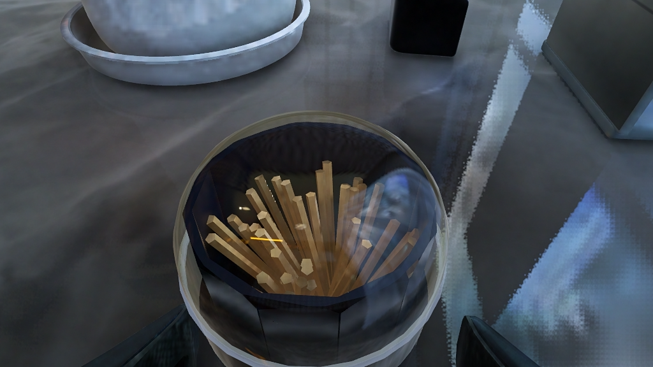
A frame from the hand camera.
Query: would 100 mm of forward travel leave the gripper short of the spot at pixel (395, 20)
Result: Yes.
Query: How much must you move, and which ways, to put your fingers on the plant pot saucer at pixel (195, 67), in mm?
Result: Left by 77 mm; up by 46 mm; forward by 141 mm.
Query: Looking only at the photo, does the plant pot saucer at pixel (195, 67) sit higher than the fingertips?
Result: Yes.
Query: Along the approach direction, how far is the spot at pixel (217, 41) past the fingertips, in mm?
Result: 152 mm.
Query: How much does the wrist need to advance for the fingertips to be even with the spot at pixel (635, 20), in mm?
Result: 118 mm.
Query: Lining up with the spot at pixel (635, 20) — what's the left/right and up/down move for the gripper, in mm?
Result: Right by 135 mm; up by 71 mm.
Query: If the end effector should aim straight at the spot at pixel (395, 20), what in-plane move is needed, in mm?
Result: Right by 38 mm; up by 69 mm.
